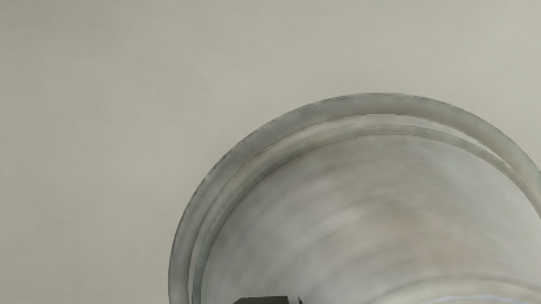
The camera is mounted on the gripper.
1. Say the depth of the spot at x=318, y=127.
The spot at x=318, y=127 sits about 19.2 cm away.
2. I want to know how far the spot at x=209, y=282 is from the camera.
The depth is 18.8 cm.
3. distance camera the spot at x=317, y=157
Looks like 18.6 cm.
4. What's the distance from my viewpoint to the spot at x=359, y=205?
The spot at x=359, y=205 sits about 17.2 cm away.
5. Tell me which of the spot at x=393, y=271 and the spot at x=175, y=285 sits nearer to the lens.
The spot at x=393, y=271 is in front.
6. What's the depth of the spot at x=430, y=168 in this frame?
18.0 cm from the camera.
